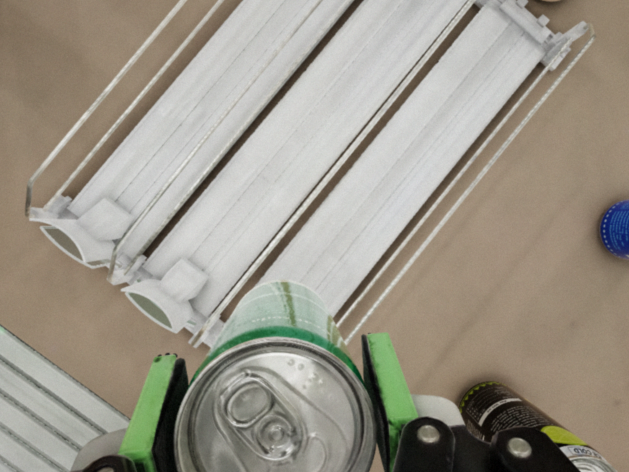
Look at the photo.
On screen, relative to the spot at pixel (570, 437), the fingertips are higher.
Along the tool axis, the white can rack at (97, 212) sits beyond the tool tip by 0.221 metres.
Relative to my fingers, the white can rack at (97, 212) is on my left.
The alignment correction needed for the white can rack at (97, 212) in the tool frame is 0.134 metres to the left and 0.025 metres down.
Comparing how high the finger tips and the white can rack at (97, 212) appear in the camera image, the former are lower.
